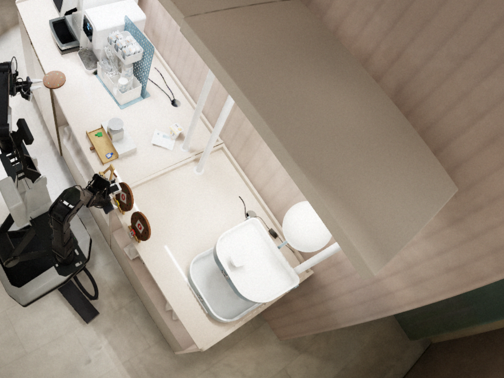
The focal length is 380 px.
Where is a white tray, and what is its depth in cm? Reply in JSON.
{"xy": [276, 279], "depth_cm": 158.1}
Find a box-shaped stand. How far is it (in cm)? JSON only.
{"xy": [112, 143], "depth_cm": 182.4}
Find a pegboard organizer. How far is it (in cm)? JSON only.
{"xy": [112, 83], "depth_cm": 192.7}
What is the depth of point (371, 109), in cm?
104.9
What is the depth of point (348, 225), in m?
0.834
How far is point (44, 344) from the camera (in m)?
2.060
